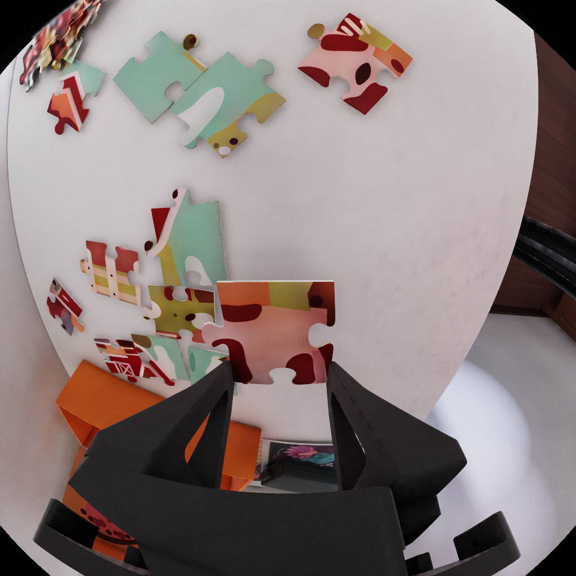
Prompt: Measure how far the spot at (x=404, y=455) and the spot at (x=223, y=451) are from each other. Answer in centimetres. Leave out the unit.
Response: 8.0

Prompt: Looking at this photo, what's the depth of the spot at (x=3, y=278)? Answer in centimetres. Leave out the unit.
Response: 13.9

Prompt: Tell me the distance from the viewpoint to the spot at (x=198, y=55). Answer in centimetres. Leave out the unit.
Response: 9.9

